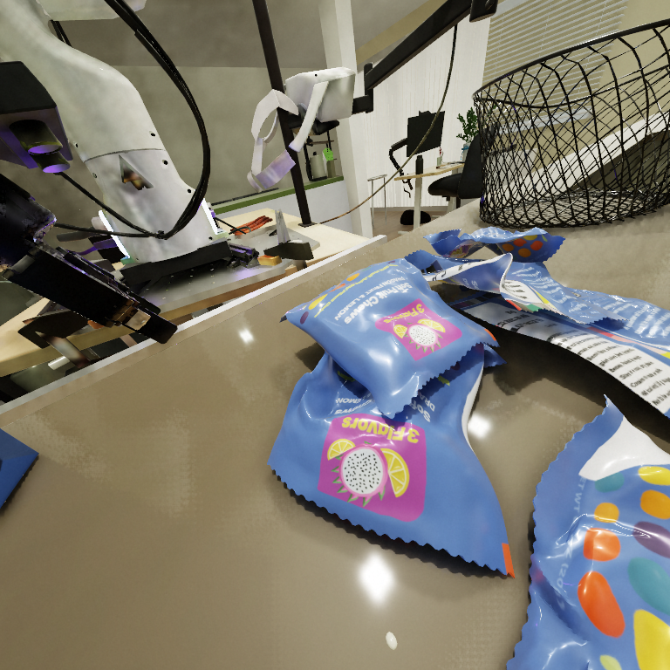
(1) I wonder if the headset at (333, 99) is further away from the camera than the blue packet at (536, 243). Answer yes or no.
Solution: yes
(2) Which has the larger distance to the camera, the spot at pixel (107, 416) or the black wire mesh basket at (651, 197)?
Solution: the black wire mesh basket at (651, 197)
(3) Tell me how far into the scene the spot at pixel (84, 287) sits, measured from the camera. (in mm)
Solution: about 170 millimeters
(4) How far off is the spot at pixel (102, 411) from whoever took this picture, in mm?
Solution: about 122 millimeters
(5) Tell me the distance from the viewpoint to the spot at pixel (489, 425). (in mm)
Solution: about 80 millimeters
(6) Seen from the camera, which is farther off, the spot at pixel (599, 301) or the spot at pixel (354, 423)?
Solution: the spot at pixel (599, 301)
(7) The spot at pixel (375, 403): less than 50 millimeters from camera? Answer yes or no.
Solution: no
